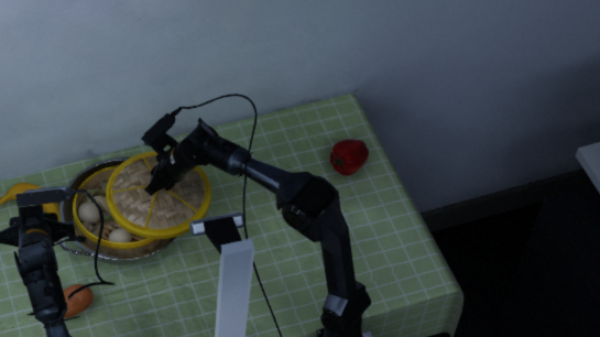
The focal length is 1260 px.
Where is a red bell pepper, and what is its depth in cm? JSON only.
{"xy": [341, 162], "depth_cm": 287.1}
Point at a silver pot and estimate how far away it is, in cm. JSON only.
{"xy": [143, 258], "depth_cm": 269.7}
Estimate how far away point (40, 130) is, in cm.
280.5
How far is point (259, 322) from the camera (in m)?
2.67
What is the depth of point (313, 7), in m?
2.78
